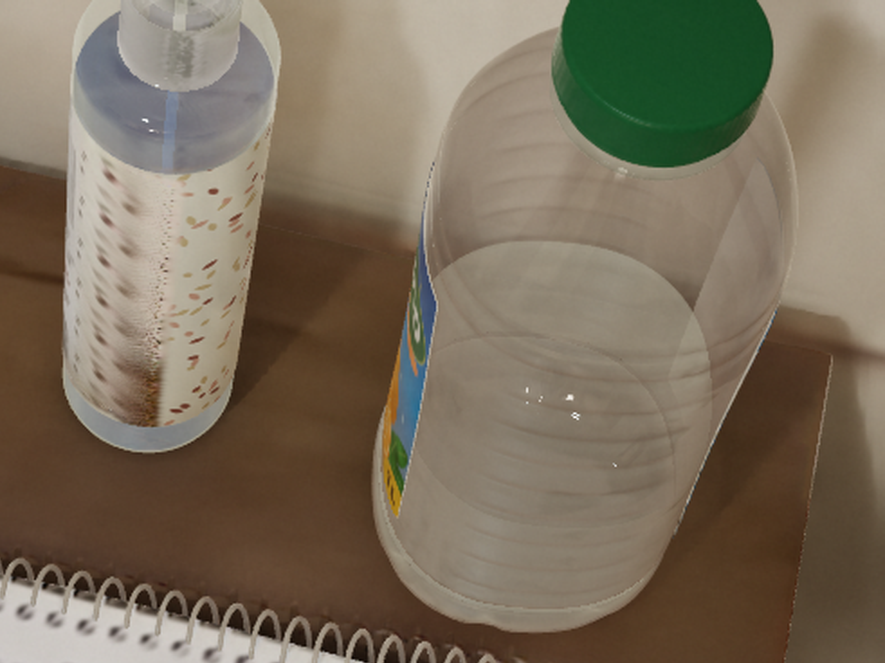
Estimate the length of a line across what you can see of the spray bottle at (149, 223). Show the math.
Physical size ~ 4.6 cm
Edge pixels: (67, 220), (257, 228)
Size in the image = sqrt((257 - 67)**2 + (228 - 220)**2) = 190 px
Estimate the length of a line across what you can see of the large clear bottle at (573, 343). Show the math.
Physical size ~ 7.7 cm
Edge pixels: (409, 294), (737, 393)
Size in the image = sqrt((737 - 409)**2 + (393 - 294)**2) = 343 px
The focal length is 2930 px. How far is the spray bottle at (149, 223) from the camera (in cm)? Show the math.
Distance = focal length * physical size / size in the image = 2930 * 4.6 / 190 = 70.9 cm
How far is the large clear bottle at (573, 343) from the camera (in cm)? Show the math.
Distance = focal length * physical size / size in the image = 2930 * 7.7 / 343 = 65.8 cm
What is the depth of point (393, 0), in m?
0.744
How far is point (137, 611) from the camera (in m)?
0.749
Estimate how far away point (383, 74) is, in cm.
77.6
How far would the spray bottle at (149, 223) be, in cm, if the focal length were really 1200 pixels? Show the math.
Distance = focal length * physical size / size in the image = 1200 * 4.6 / 190 = 29.1 cm
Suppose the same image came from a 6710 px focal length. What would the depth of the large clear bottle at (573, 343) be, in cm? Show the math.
Distance = focal length * physical size / size in the image = 6710 * 7.7 / 343 = 150.6 cm
